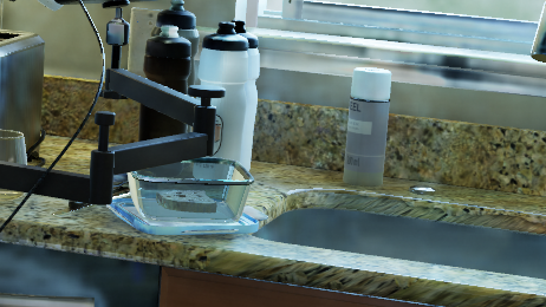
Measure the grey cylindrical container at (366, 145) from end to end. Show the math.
Real size ≈ 18.0 cm
Edges: (362, 186), (372, 68)
Size in pixels = √((372 − 362)² + (186 − 68)²) = 118 px
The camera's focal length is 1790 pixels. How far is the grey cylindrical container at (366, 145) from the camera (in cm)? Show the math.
Distance = focal length × real size / size in pixels = 1790 × 18.0 / 118 = 273.1 cm
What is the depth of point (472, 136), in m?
2.742
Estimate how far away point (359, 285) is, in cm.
217.5
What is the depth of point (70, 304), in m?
2.330
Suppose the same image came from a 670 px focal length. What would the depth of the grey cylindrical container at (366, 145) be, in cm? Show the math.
Distance = focal length × real size / size in pixels = 670 × 18.0 / 118 = 102.2 cm
